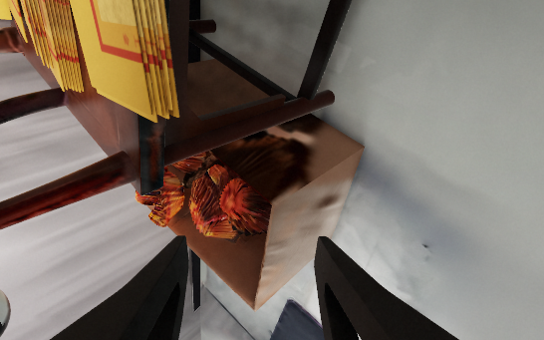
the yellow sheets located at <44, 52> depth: 372 mm
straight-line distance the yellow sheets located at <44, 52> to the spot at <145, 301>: 439 mm
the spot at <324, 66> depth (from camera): 579 mm
